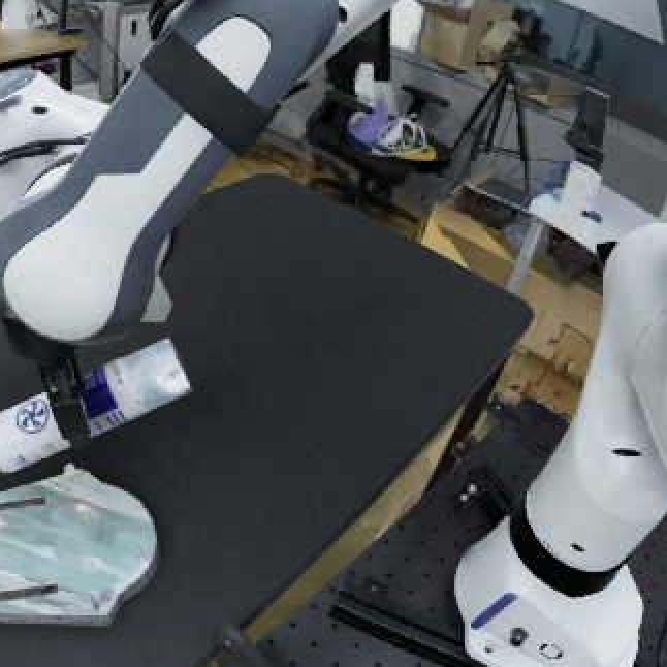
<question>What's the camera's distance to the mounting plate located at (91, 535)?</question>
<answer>About 60 centimeters.</answer>
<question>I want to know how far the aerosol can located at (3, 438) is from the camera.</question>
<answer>About 55 centimeters.</answer>
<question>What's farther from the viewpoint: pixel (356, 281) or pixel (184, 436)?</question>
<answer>Pixel (356, 281).</answer>
